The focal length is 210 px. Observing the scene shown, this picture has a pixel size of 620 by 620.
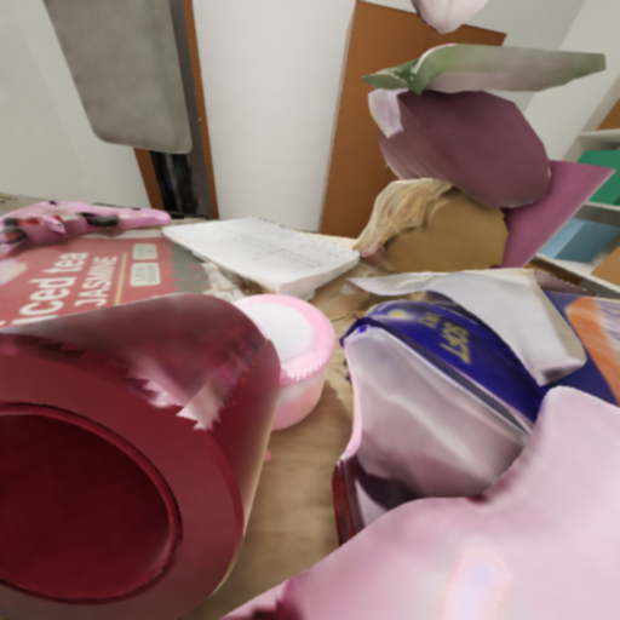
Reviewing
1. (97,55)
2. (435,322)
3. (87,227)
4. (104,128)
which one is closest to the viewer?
(435,322)

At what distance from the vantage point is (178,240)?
227 mm

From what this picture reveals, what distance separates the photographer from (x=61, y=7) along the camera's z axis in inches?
12.67

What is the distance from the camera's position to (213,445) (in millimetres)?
32

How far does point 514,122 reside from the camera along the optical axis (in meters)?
0.148

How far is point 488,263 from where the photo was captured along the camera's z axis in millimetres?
223

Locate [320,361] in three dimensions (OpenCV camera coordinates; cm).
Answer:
(0.4, 2.0, 8.1)

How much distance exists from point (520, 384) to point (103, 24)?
0.677 m

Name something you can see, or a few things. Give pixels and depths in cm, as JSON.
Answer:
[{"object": "white notebook", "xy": [264, 252], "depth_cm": 22.1}, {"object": "plum-purple bouquet", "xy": [489, 132], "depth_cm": 14.9}]

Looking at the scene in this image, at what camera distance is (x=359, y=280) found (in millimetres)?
171

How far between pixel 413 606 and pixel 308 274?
170 millimetres

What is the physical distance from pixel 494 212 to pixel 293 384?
0.815ft

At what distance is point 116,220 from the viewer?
0.766 ft

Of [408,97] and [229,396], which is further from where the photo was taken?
[408,97]

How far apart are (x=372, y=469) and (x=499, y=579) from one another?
39 mm

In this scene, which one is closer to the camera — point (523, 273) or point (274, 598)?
point (274, 598)

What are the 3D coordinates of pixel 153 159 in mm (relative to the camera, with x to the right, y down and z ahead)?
(-402, -387, 529)

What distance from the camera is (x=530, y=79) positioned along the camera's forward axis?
0.114 m
